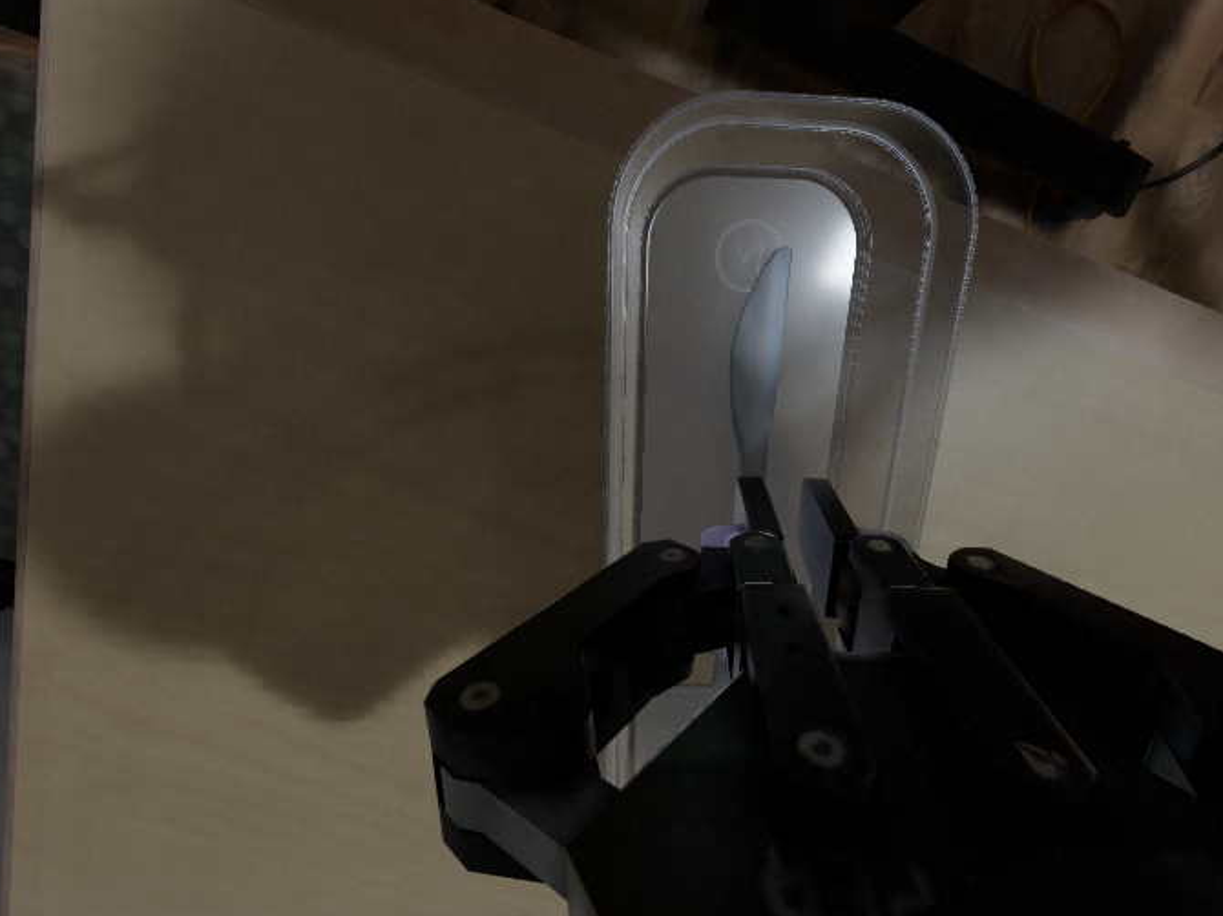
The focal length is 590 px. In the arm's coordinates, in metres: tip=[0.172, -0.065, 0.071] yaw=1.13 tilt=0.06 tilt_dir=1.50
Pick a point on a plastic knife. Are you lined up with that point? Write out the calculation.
Plastic knife: at (758, 325)
Where the gripper would land: (762, 479)
Offset right in the picture: about -0.004 m
Offset up in the picture: about 0.051 m
Picture right, in the arm's axes = (cos(yaw), sin(yaw)) = (cos(1.13), sin(1.13)) = (0.427, 0.904)
Picture up, in the arm's axes = (-sin(yaw), cos(yaw)) = (-0.904, 0.427)
Move = offset right * picture right + offset up * picture up = -0.004 * (0.427, 0.904) + 0.051 * (-0.904, 0.427) = (-0.048, 0.018) m
Target = tip + move = (0.172, -0.065) + (-0.048, 0.018) = (0.124, -0.047) m
Distance to move = sqrt((-0.048)^2 + 0.018^2) = 0.051 m
Lined up (within 0.02 m)? 0.051 >= 0.02, so no
